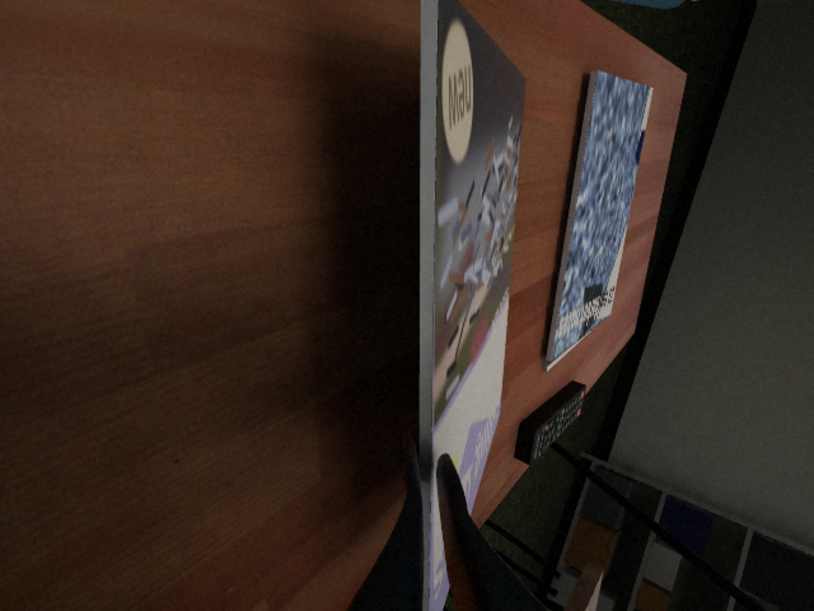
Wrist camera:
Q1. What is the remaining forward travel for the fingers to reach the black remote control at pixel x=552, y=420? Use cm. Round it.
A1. approximately 25 centimetres

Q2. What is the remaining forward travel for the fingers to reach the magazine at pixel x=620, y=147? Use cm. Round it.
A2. approximately 33 centimetres

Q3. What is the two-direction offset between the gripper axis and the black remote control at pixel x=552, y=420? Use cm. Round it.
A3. right: 15 centimetres; down: 15 centimetres

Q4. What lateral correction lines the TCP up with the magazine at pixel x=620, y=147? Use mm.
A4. right: 213 millimetres

